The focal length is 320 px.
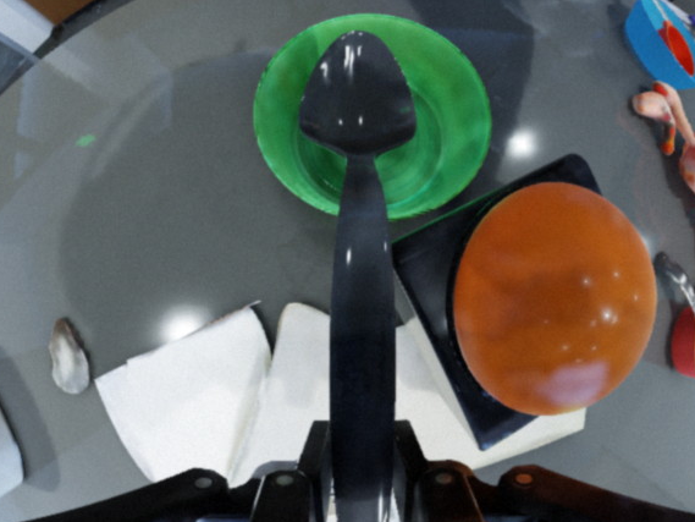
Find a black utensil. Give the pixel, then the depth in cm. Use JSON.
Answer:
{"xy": [381, 117], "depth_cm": 15.2}

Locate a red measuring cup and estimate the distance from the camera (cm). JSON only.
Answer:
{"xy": [691, 353], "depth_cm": 15.0}

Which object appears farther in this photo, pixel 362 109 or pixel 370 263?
pixel 362 109

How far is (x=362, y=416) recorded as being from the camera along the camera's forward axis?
9.1 cm

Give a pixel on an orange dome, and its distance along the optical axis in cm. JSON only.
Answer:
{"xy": [485, 309], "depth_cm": 8.6}

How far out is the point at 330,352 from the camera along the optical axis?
96 millimetres

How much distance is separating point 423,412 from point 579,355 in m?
0.132

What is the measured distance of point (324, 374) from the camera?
0.599 ft

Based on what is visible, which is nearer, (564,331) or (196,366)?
(564,331)

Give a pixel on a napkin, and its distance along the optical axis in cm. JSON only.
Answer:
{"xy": [166, 399], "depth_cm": 18.3}

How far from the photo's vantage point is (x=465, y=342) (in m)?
0.095

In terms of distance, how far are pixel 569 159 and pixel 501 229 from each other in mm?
65

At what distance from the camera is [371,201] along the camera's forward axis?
0.348ft

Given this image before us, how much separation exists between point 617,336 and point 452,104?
154 mm

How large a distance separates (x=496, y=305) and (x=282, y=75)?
15.6cm

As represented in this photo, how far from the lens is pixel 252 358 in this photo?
182mm

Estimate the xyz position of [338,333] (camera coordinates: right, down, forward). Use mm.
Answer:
(-3, 22, 97)

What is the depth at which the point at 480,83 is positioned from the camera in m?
0.138

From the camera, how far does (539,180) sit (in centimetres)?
10.9

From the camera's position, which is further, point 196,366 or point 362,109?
point 196,366

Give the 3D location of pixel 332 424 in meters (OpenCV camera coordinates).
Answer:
(-0.005, 0.051, 0.090)
